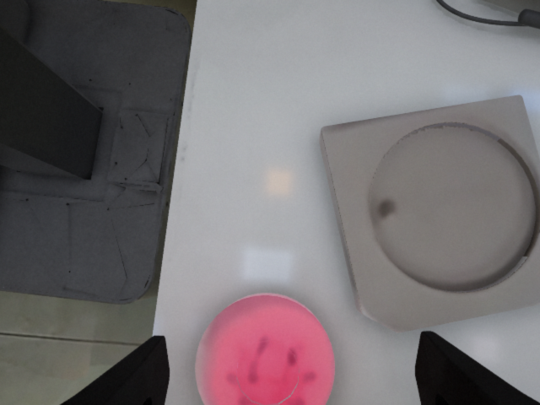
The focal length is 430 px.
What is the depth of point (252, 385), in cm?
15.1
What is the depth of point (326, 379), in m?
0.149
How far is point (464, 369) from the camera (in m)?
0.085
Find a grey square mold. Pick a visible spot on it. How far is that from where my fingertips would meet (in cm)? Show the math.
Where the fingertips would meet: pixel (291, 352), depth ~ 11.2 cm
Grey square mold: pixel (467, 207), depth ~ 16.2 cm
Ahead = object depth - fingertip depth = 16.2 - 11.2 = 5.0 cm
Right of the fingertips ~ 6.7 cm
Down from the fingertips ~ -3.7 cm
Total distance = sqrt(ahead**2 + right**2 + down**2) = sqrt(5.0**2 + 6.7**2 + (-3.7)**2) = 9.1 cm
